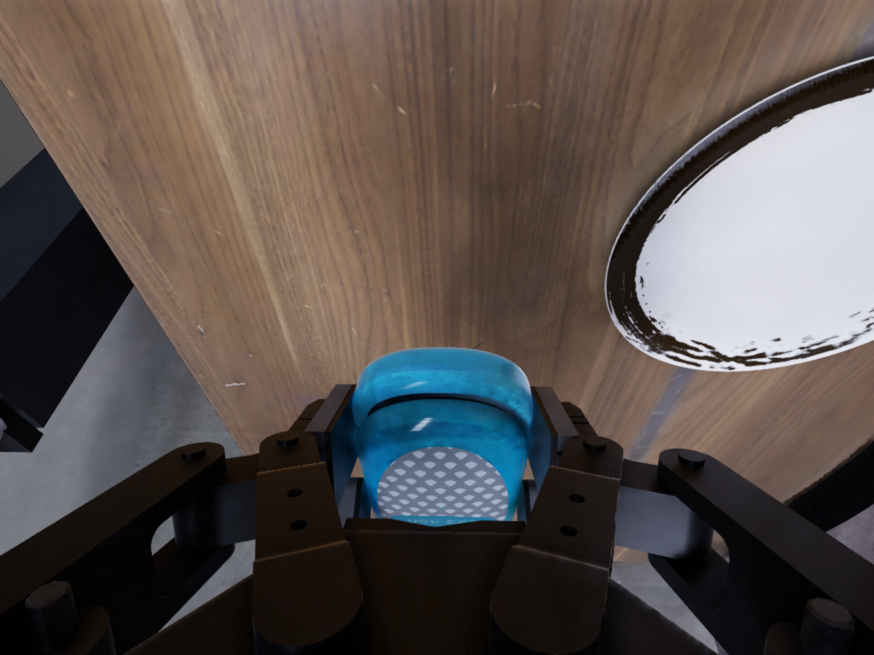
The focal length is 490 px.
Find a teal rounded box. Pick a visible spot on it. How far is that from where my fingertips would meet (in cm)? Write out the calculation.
Where the fingertips would meet: at (442, 419), depth ≈ 15.1 cm
Teal rounded box: at (476, 452), depth ≈ 13.2 cm
Ahead = object depth - fingertip depth = 13.2 - 15.1 = -1.9 cm
Right of the fingertips ≈ 0.9 cm
Down from the fingertips ≈ 0.6 cm
Straight-line distance = sqrt(ahead^2 + right^2 + down^2) = sqrt((-1.9)^2 + 0.9^2 + 0.6^2) = 2.2 cm
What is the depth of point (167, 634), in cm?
6.1
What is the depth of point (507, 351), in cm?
44.3
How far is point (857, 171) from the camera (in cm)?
29.7
